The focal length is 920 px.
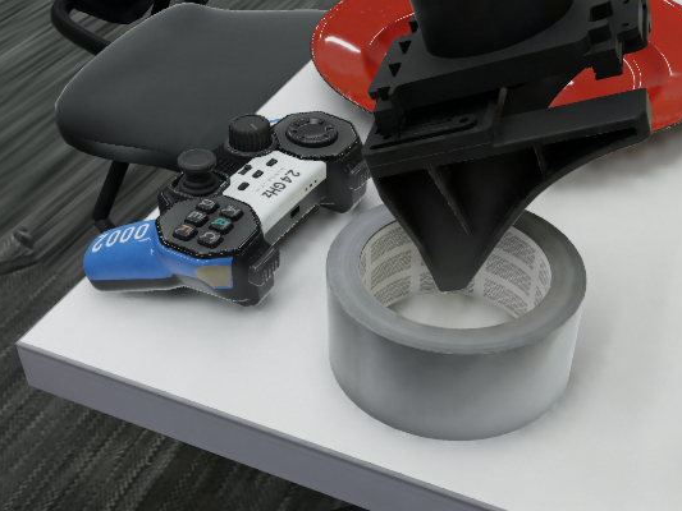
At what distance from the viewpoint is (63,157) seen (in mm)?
1925

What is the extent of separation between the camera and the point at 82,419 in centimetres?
134.6

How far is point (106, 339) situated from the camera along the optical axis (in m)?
0.409

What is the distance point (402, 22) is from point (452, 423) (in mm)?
371

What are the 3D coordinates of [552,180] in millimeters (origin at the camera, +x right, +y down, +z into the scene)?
(76, -27, 331)

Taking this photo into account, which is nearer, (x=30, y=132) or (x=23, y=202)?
(x=23, y=202)

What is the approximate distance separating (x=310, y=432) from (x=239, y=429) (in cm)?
3.0

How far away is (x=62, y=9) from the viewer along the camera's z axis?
5.416 feet

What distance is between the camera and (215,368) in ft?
1.290

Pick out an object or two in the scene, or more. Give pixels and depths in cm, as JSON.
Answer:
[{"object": "grey tape roll", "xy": [385, 270], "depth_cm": 40.8}]

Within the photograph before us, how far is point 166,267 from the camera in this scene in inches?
16.07

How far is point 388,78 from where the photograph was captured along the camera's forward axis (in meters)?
0.358

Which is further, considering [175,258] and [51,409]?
[51,409]

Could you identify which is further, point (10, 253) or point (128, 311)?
point (10, 253)

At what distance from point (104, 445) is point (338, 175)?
3.142 feet

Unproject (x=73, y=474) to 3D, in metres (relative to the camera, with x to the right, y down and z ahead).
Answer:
(-0.371, 0.304, 1.267)

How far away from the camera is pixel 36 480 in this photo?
1259 mm

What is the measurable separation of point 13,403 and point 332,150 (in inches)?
42.01
